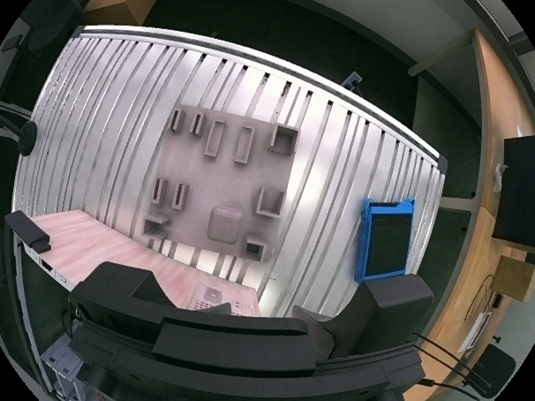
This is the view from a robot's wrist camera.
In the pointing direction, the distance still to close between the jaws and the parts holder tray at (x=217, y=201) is 0.184 m.
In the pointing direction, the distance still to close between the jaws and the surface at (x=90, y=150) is 0.183 m.
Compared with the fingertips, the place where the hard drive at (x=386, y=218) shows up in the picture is higher.
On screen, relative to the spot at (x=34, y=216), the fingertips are lower.
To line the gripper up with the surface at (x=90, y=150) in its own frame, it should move 0.321 m to the left and 0.109 m up.
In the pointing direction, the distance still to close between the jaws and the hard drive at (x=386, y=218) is 0.191 m.
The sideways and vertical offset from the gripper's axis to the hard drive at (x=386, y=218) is 0.208 m to the right and 0.020 m down.
